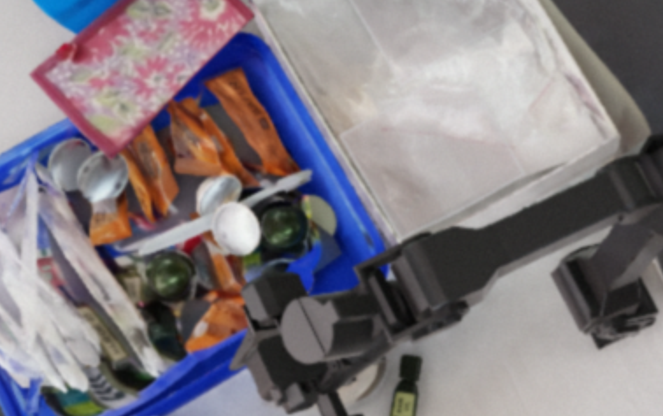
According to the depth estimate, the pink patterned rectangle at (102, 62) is 2.97 m from the camera.
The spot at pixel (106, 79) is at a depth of 2.96 m.
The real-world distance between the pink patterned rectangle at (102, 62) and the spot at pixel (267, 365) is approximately 0.56 m.
